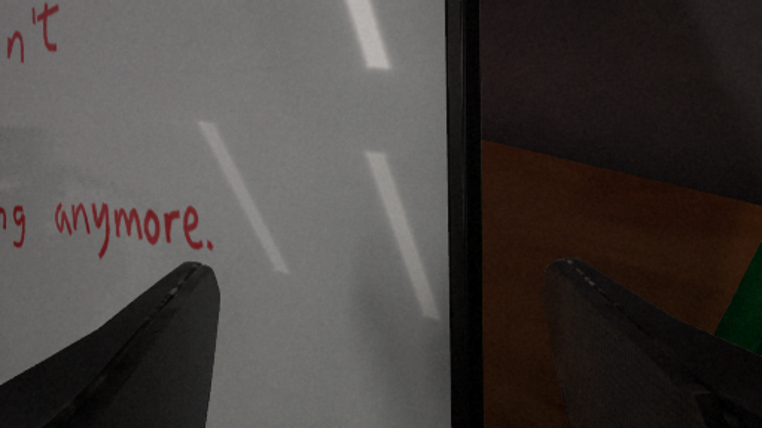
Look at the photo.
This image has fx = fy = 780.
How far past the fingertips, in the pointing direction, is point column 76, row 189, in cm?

About 9.4 centimetres, forward only.

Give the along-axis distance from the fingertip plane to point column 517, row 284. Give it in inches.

Roughly 3.0 inches.

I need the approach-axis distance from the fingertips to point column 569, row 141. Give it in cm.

It's 14.9 centimetres.

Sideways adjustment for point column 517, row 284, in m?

For point column 517, row 284: 0.058 metres right.

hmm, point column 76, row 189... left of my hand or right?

Pretty sure it's left.

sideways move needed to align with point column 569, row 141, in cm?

Approximately 9.2 centimetres right.

